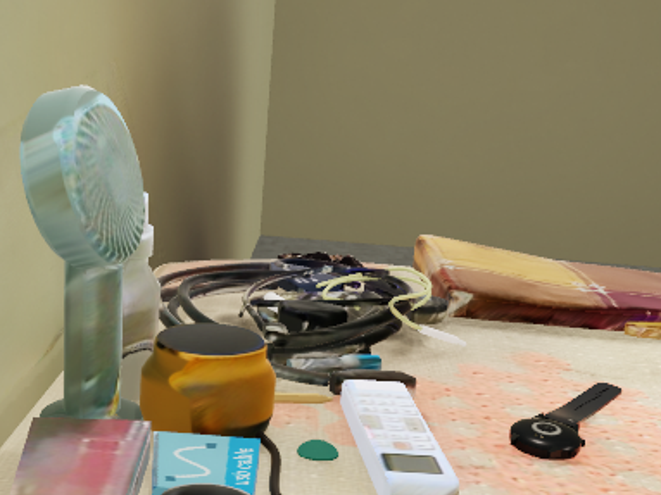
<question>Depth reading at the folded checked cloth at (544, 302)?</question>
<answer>0.830 meters</answer>
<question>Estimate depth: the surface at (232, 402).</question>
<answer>0.526 meters</answer>
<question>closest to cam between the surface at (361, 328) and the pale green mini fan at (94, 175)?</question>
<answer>The pale green mini fan at (94, 175)</answer>
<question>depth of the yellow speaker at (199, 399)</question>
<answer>0.522 meters</answer>
